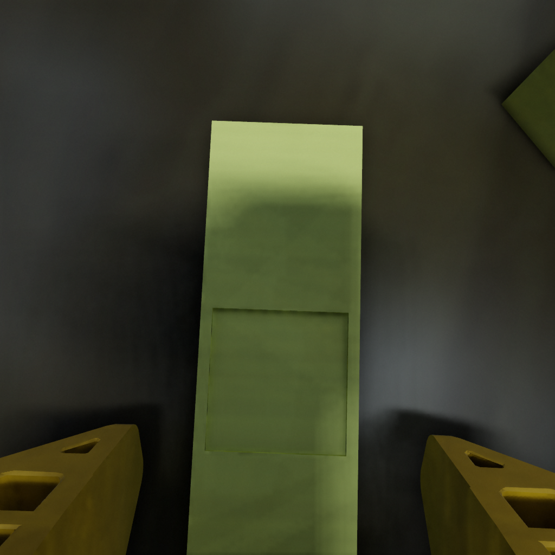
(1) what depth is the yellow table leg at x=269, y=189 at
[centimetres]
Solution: 8.7
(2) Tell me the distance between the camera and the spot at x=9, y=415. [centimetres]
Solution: 11.1
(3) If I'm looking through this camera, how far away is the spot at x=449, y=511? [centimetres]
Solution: 7.8
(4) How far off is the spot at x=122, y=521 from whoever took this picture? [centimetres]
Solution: 8.4
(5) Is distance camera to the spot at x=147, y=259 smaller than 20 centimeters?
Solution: yep
